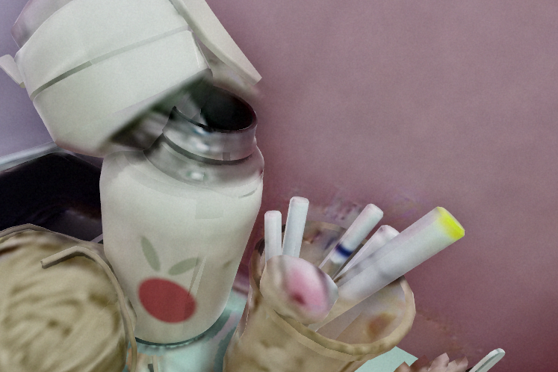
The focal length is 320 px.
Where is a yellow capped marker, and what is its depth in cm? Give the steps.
Pixel: (431, 233)
Opposite edges: (370, 254), (389, 283)
Span in pixels = √((389 − 370)² + (283 − 254)²) = 35 px
True span ≈ 1.6 cm
Distance = focal length × true span ÷ span in pixels = 320 × 1.6 ÷ 35 = 14.6 cm
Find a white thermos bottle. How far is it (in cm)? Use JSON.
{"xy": [173, 219], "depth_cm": 13.8}
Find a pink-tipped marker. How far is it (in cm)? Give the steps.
Pixel: (314, 288)
Opposite edges: (263, 272), (332, 307)
Span in pixels = √((332 − 263)² + (307 − 272)²) = 77 px
True span ≈ 3.1 cm
Distance = focal length × true span ÷ span in pixels = 320 × 3.1 ÷ 77 = 12.9 cm
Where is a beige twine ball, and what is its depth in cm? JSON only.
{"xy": [19, 353], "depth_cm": 13.1}
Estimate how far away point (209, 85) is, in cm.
15.1
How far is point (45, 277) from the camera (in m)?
0.146
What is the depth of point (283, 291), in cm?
12.4
